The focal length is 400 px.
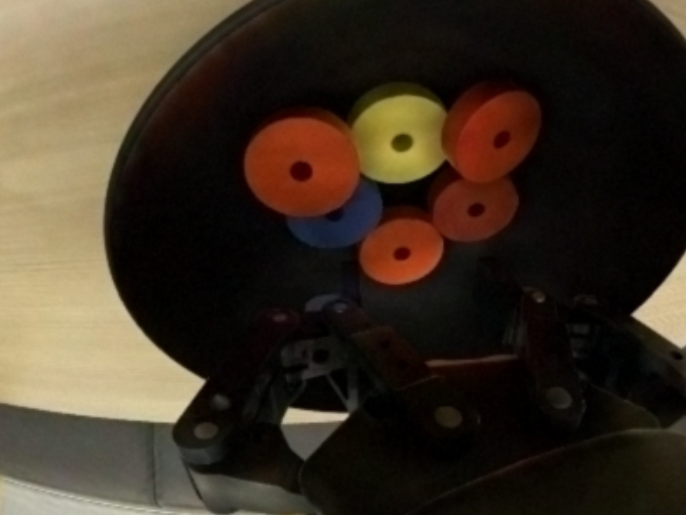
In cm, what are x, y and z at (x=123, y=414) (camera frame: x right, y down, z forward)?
(-23.6, 16.8, 35.9)

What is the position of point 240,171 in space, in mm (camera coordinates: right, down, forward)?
(-36, -30, 133)

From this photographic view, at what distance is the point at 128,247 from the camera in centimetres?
8.5

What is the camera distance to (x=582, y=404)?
69mm

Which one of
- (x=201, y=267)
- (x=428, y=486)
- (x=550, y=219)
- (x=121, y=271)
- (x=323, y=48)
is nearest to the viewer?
(x=428, y=486)

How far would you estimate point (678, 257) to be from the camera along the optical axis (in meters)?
0.10

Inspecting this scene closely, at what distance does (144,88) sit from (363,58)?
2.89 inches

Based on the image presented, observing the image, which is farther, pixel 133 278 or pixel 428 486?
pixel 133 278

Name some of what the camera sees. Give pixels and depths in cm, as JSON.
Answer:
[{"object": "yellow circle", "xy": [397, 117], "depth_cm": 11.7}, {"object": "orange circle", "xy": [388, 245], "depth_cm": 16.0}, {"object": "red circle", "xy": [491, 116], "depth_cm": 10.9}]

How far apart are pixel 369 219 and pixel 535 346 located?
0.08m

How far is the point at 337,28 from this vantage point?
0.10 metres

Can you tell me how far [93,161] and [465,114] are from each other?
137 mm

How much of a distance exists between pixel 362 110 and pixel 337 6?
3.6cm

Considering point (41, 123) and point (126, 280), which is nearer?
point (126, 280)

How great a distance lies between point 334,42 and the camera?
0.10 m

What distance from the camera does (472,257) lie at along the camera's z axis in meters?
0.18

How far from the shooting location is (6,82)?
0.10m

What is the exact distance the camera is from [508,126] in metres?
0.11
